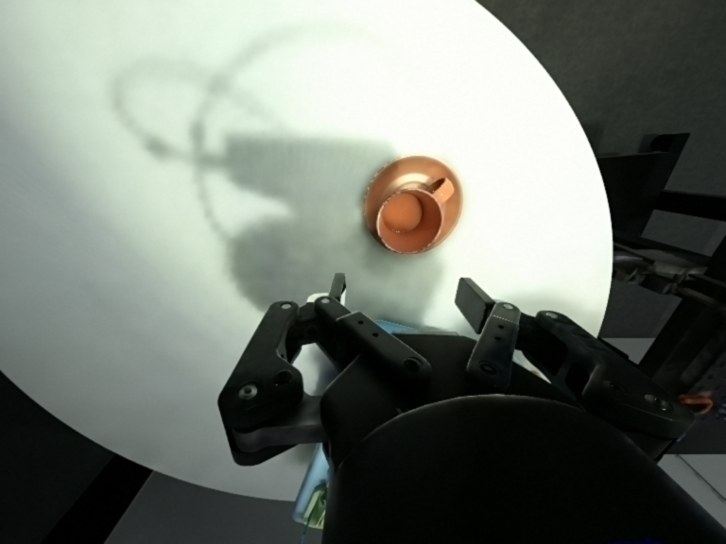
From where the picture was taken, point (42, 531) is about 68.4 centimeters away.
From the viewpoint of this photo, the orange cup at (422, 225) is 23.7 centimeters away.
The z-distance from the camera to point (211, 343) is 33.2 centimeters.
Point (619, 213) sits 110.1 centimeters from the camera.
